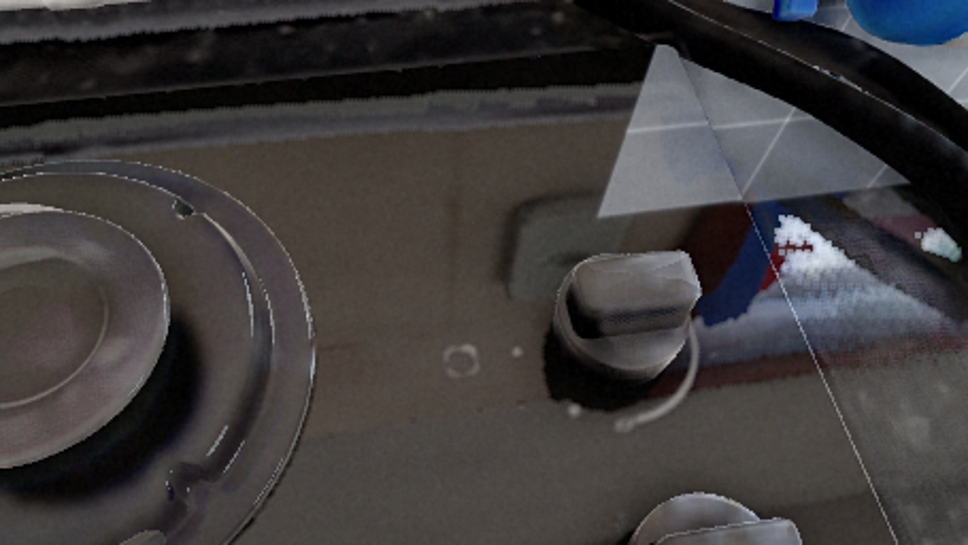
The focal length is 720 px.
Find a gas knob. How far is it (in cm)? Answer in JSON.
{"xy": [624, 309], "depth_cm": 18.3}
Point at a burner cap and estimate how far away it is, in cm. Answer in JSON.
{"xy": [67, 318], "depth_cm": 16.8}
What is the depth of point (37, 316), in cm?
16.8
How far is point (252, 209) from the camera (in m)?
0.228
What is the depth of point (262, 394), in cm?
19.2
